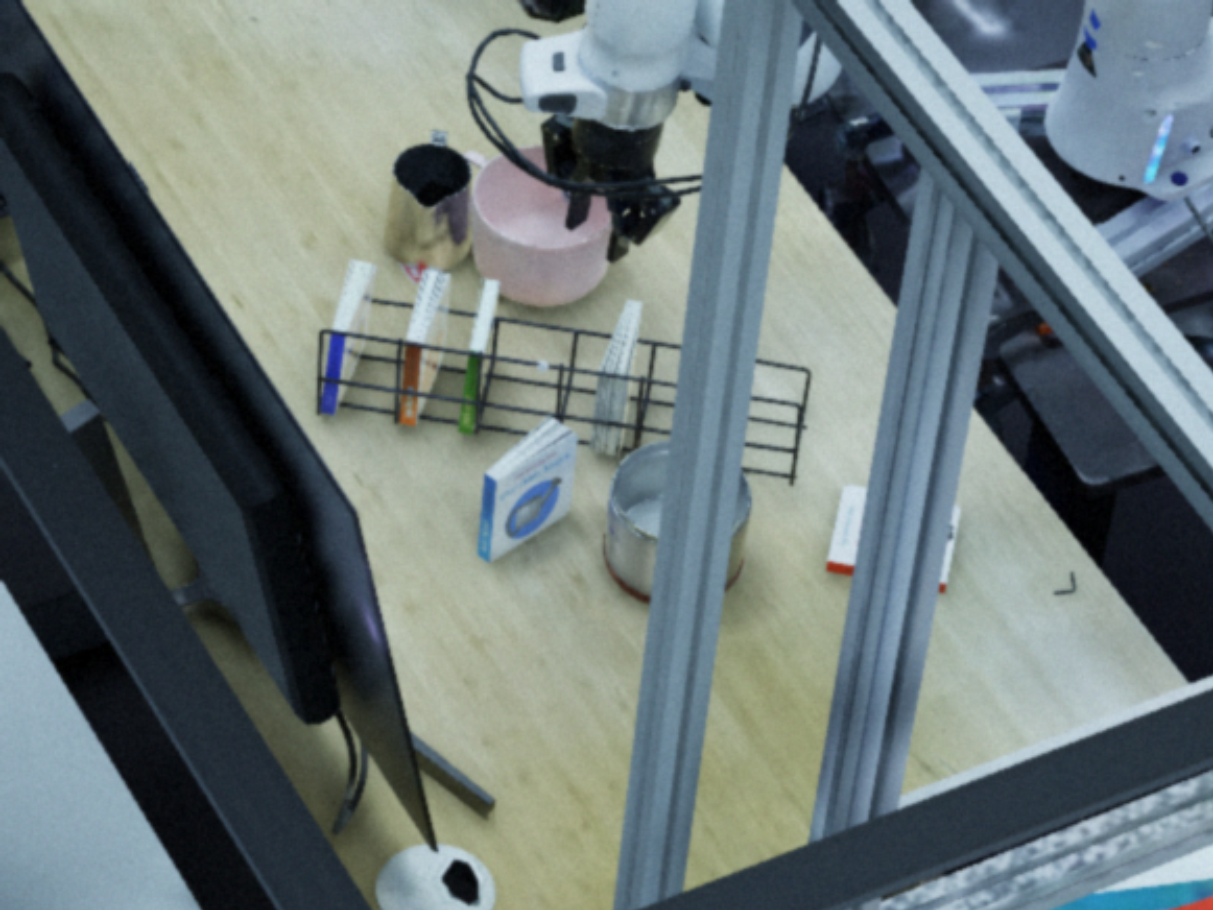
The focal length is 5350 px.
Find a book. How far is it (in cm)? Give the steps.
Pixel: (527, 472)
Opposite edges: (478, 535), (575, 448)
Apparent span = √((575 − 478)² + (535 − 448)²) = 130 px
Actual span ≈ 10.6 cm
Depth = focal length × actual span ÷ apparent span = 5350 × 10.6 ÷ 130 = 436.2 cm
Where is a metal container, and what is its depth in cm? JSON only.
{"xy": [443, 222], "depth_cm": 454.9}
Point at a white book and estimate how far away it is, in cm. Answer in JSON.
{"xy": [433, 322], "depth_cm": 441.4}
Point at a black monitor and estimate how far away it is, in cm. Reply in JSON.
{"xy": [301, 591], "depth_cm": 395.1}
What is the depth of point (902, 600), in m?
3.317
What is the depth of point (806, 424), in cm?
451.3
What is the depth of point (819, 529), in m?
4.434
